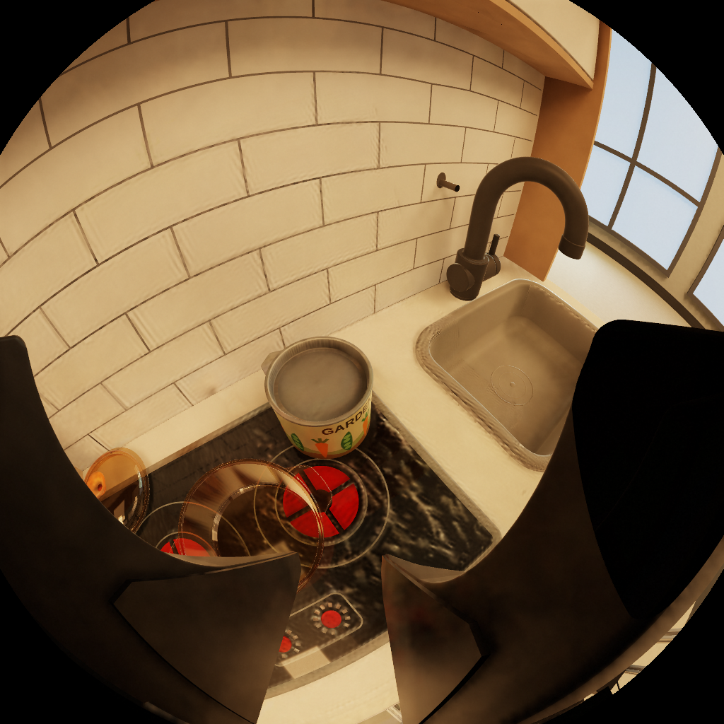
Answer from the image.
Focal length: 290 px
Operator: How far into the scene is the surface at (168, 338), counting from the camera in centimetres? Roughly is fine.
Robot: 17 centimetres
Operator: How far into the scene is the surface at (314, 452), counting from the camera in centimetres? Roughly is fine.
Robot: 18 centimetres
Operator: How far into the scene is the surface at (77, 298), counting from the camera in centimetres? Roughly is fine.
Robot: 11 centimetres
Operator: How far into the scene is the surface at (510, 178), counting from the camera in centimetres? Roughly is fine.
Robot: 19 centimetres
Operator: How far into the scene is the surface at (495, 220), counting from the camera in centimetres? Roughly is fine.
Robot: 31 centimetres
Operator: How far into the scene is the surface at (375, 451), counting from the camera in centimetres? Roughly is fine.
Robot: 20 centimetres
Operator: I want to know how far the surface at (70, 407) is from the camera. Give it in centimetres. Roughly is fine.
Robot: 13 centimetres
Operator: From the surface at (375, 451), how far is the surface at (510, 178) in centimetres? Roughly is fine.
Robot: 25 centimetres
